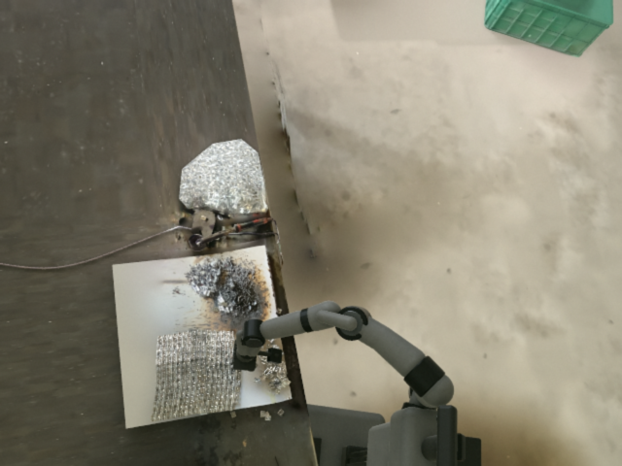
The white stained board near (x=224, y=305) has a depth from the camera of 199 cm.
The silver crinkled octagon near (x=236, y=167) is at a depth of 219 cm.
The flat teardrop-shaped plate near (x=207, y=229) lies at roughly 210 cm from the camera.
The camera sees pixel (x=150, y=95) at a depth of 225 cm.
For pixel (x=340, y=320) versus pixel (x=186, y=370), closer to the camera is pixel (x=340, y=320).
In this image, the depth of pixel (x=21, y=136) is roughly 208 cm.
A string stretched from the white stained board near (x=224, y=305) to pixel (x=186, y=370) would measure 23 cm.
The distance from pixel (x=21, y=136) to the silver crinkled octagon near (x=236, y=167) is 73 cm.
